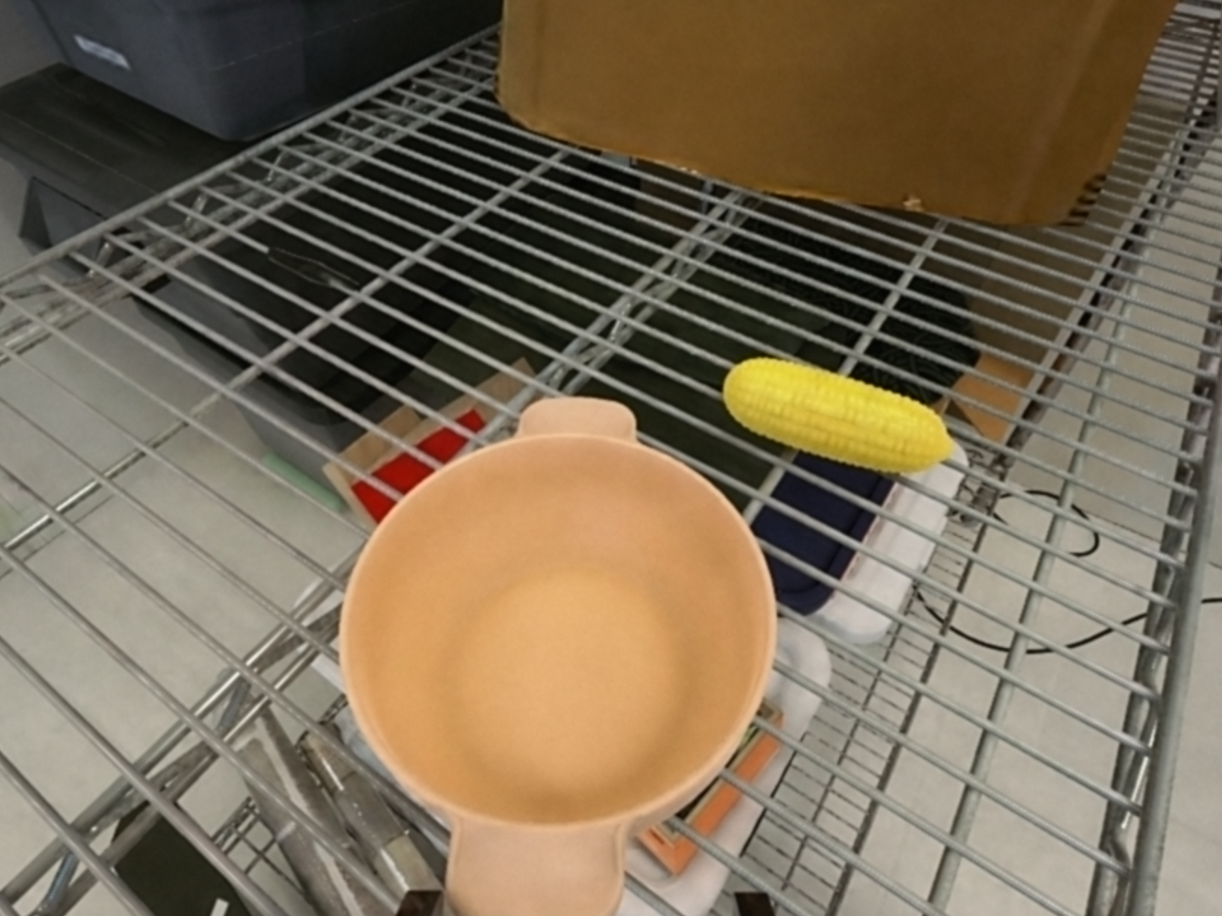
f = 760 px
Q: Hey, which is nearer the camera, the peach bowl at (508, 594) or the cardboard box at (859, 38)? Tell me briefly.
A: That would be the peach bowl.
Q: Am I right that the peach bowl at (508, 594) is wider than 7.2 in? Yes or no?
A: no
